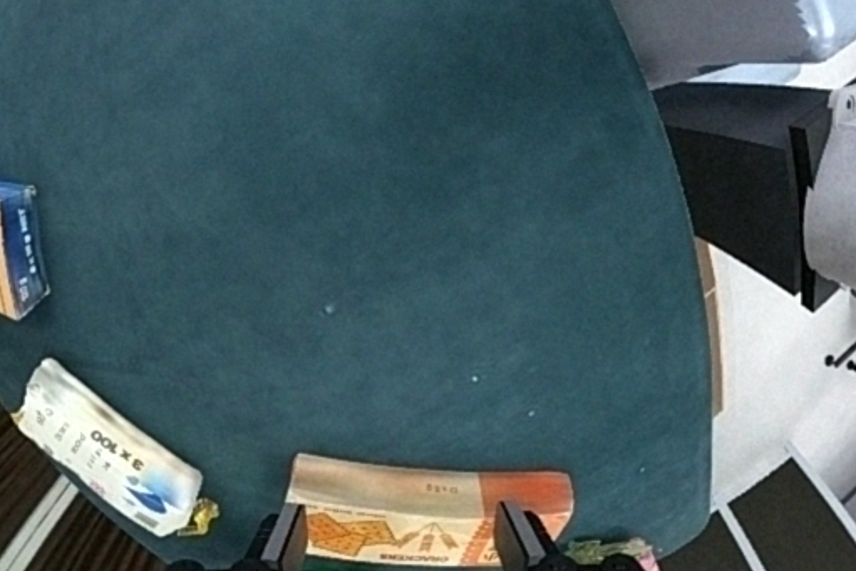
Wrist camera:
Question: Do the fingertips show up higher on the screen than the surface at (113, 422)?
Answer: No.

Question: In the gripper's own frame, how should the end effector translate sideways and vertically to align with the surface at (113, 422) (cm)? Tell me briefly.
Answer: It's 24.3 centimeters left and 4.6 centimeters down.

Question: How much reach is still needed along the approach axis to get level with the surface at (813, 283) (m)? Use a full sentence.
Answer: The gripper's remaining advance to be level with the surface at (813, 283) is 0.080 meters.

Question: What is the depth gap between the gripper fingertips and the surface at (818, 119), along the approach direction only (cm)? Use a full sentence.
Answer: Looking down the gripper's axis, the fingertips are behind the surface at (818, 119) by 3.3 centimeters.

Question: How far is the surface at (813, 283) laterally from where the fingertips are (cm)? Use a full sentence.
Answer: Compared with the fingertips, the surface at (813, 283) sits off to the side by 35.0 centimeters right.

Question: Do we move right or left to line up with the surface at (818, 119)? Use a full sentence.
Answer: Compared with the jaws, the surface at (818, 119) is off to the right.

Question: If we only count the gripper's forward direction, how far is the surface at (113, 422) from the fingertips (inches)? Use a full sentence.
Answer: Along the gripper's pointing direction, the surface at (113, 422) lies ahead of the fingertips by 5.8 inches.

